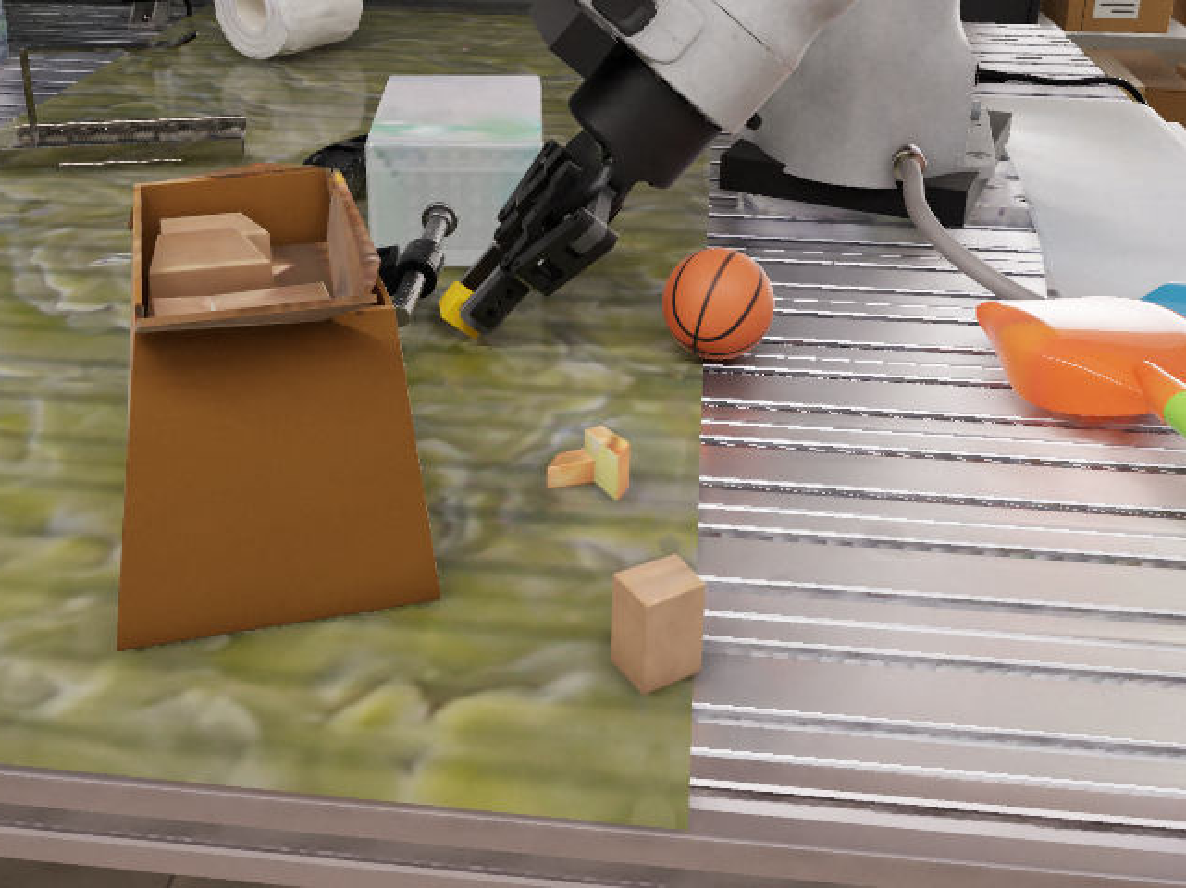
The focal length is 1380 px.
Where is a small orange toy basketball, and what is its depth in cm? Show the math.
Position in the image: (729, 302)
Opposite edges: (662, 303), (775, 303)
Apparent span = 775 − 662 = 113 px
Physical span ≈ 6.1 cm
Depth = focal length × physical span / apparent span = 1380 × 6.1 / 113 = 74.5 cm
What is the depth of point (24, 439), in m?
0.685
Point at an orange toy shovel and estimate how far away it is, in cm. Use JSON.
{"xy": [1146, 356], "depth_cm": 67.2}
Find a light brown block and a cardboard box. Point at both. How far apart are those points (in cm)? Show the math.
Light brown block: at (652, 594), depth ≈ 50.1 cm
Cardboard box: at (276, 511), depth ≈ 52.7 cm
Difference across the image ≈ 14.4 cm
Depth difference = 52.7 − 50.1 = 2.6 cm
Distance = √(difference across the image² + depth difference²) = √(14.4² + 2.6²) = 14.6 cm
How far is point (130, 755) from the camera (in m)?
0.482
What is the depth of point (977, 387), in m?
0.756
